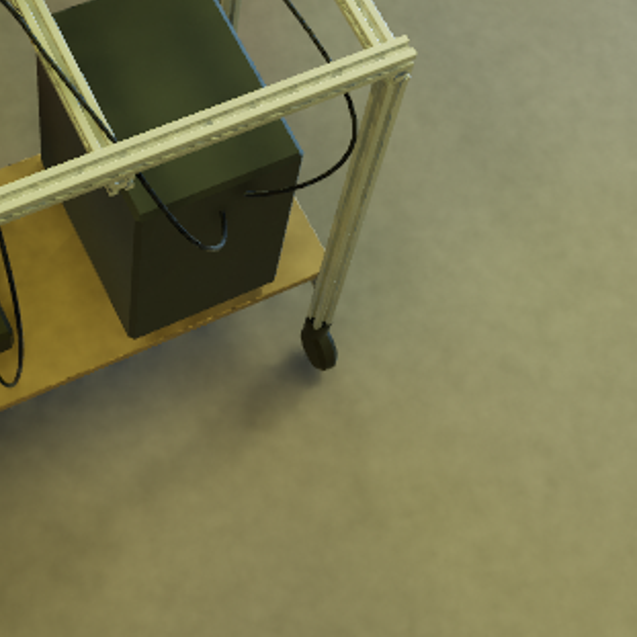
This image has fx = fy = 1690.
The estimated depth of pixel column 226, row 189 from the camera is 4.7 feet.
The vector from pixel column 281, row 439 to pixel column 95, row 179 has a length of 2.1 feet.
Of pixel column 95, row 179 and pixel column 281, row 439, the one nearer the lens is pixel column 95, row 179.
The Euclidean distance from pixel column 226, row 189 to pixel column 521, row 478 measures 1.8 feet.
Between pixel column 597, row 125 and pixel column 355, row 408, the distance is 1.6 feet.
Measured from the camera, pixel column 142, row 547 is 5.7 feet away.
